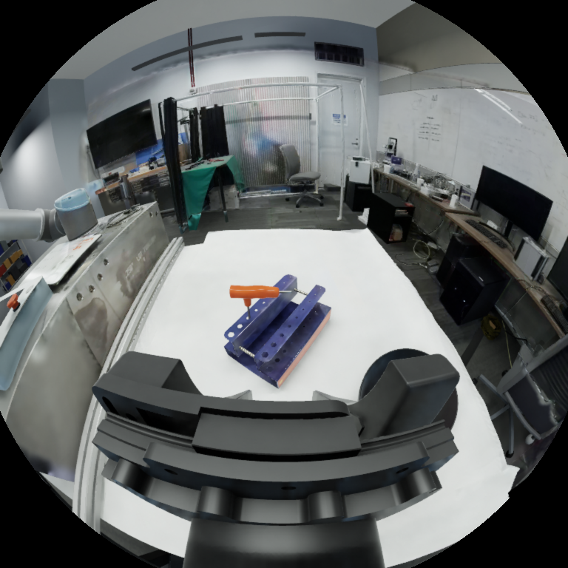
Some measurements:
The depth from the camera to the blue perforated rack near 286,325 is 34.2 centimetres.
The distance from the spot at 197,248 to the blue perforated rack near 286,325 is 52.4 centimetres.
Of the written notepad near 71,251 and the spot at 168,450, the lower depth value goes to the spot at 168,450.
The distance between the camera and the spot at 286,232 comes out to 73.8 centimetres.
